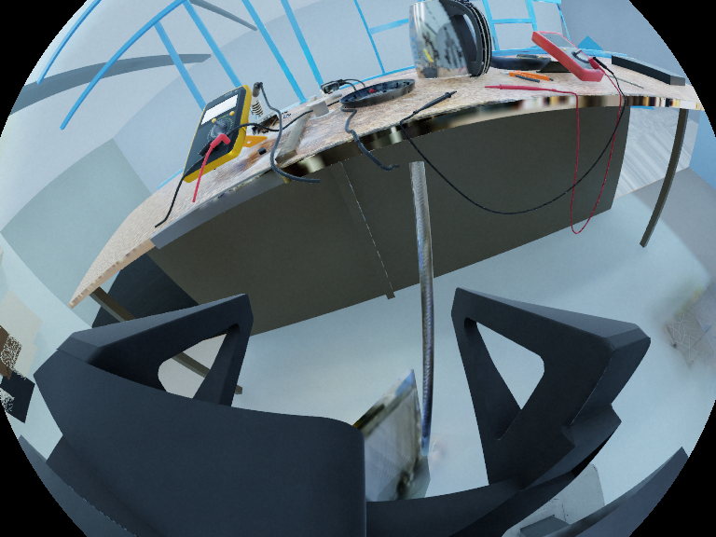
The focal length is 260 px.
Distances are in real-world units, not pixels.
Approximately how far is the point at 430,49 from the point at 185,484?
0.627m

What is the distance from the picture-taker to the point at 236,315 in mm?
94

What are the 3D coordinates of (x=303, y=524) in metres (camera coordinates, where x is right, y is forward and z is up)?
(-0.005, 0.015, -0.023)

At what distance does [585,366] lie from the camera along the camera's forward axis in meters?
0.035

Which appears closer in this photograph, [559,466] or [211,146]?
[559,466]

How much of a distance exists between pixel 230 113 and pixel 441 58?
43.8 centimetres

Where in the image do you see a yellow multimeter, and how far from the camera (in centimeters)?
(227, 118), 41.3 centimeters

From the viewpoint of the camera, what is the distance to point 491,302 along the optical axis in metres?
0.075

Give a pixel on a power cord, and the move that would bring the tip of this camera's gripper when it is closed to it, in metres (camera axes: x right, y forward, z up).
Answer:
[300, 178], offset (-0.077, 0.238, 0.141)

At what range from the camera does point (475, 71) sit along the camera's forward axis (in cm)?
39.5

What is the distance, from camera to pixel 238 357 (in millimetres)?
93

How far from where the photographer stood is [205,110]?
0.441m

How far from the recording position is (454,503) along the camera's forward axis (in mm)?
44

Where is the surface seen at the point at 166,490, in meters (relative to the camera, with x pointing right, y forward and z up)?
(-0.022, 0.016, -0.025)

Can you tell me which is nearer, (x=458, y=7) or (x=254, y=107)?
(x=458, y=7)

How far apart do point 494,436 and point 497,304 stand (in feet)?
0.145

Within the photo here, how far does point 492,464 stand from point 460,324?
0.057 m

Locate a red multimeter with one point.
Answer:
(556,48)

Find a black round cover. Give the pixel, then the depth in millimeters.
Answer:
[373, 92], 528 millimeters

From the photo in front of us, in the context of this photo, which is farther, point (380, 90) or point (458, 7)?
point (380, 90)

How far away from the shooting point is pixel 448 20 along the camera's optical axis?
1.100 feet
